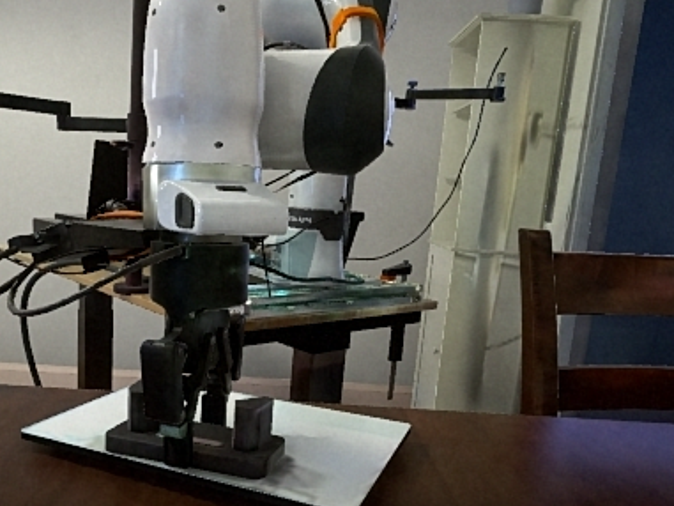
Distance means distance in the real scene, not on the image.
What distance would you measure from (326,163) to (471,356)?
6.079 ft

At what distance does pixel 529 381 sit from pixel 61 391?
1.762 ft

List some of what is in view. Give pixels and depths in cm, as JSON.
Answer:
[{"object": "white board", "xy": [308, 473], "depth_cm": 45.1}]

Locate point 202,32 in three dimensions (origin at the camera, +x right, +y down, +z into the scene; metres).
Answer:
(-0.089, -0.142, 0.407)

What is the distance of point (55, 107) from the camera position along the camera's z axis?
1127mm

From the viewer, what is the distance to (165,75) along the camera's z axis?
410mm

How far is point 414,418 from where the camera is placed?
65.4cm

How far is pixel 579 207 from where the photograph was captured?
2.053m

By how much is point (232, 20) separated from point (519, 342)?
2017mm

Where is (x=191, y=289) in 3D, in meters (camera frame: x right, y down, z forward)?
(-0.104, 0.026, 0.425)

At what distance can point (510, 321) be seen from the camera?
7.323 feet

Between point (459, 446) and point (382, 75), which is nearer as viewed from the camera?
point (382, 75)

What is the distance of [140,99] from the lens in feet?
3.711

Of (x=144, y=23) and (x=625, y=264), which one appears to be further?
(x=144, y=23)

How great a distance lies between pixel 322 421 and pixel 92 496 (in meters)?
0.227

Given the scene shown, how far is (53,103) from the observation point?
1124 mm

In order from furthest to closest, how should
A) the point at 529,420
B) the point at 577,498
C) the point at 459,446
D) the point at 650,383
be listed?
the point at 650,383 > the point at 529,420 > the point at 459,446 > the point at 577,498

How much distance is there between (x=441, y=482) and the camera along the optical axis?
50.4 centimetres
